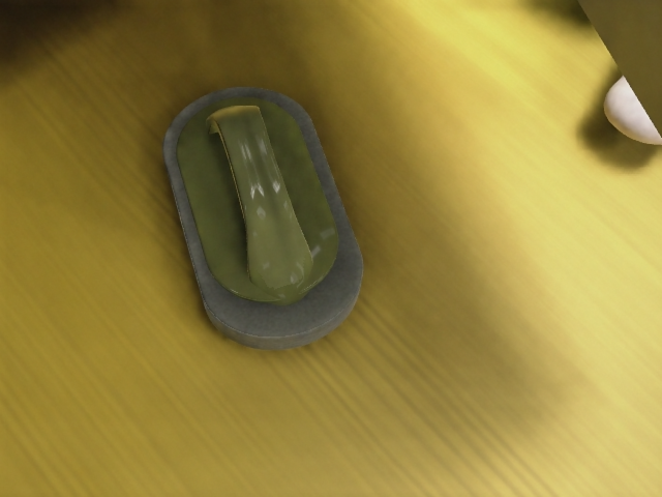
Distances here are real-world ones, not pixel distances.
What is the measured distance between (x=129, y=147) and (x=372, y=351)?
0.17 m

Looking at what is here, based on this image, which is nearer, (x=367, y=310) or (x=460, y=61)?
(x=367, y=310)

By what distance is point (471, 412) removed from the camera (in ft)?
1.20

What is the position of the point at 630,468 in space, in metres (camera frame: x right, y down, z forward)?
(0.137, 0.101, 0.359)

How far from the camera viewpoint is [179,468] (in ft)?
1.15

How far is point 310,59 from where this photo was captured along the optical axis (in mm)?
446

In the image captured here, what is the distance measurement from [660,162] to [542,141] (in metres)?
0.07

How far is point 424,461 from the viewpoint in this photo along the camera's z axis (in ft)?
1.17

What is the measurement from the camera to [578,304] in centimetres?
39.1

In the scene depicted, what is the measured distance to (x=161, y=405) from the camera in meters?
0.36

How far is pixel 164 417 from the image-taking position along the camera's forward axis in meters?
0.36

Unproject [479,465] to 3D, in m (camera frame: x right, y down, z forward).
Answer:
(0.067, 0.098, 0.357)

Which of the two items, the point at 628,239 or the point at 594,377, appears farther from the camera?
the point at 628,239

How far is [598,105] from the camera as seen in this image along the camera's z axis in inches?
17.40

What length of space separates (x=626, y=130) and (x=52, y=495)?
325mm

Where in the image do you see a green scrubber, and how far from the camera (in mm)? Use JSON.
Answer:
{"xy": [253, 200], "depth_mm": 345}

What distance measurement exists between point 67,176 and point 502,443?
255 millimetres

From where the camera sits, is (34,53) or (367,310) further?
(34,53)
